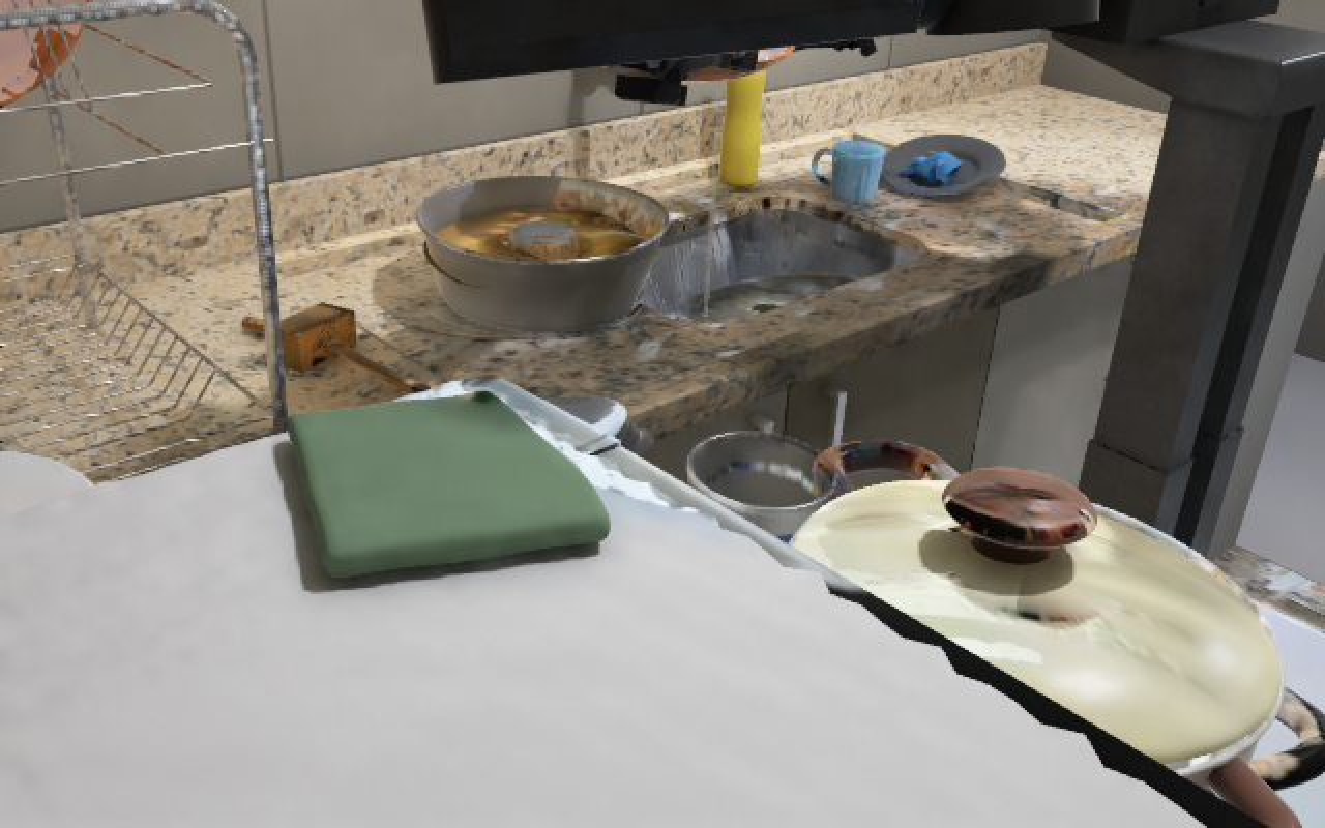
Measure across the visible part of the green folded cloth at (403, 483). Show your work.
Physical size ~ 11.0 cm
Endpoints: (306, 496), (573, 461)
Size in the image = sqrt((573 - 306)**2 + (496 - 461)**2) = 269 px
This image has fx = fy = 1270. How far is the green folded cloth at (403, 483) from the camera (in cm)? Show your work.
Depth = focal length * physical size / size in the image = 1270 * 11.0 / 269 = 51.9 cm
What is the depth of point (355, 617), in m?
0.463
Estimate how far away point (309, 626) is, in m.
0.457
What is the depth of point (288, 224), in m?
1.520
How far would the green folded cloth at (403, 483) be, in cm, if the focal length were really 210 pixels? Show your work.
Depth = focal length * physical size / size in the image = 210 * 11.0 / 269 = 8.6 cm
